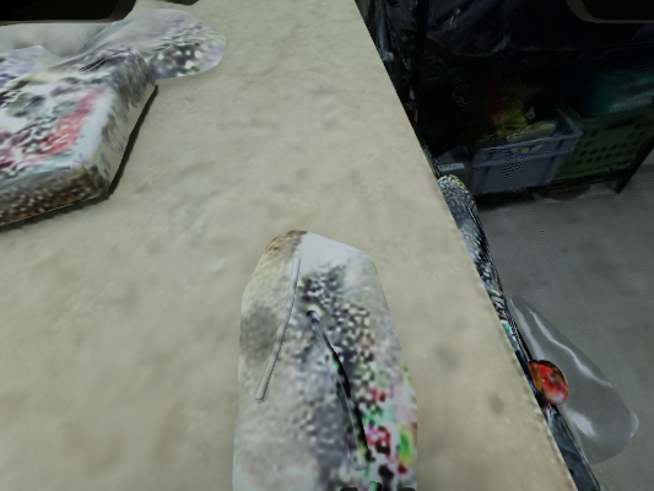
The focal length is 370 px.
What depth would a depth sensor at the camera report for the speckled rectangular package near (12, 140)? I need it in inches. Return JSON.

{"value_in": 7.2}

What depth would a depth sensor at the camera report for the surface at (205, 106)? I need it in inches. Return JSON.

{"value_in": 9.1}

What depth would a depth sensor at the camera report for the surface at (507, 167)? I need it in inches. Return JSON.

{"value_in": 43.6}

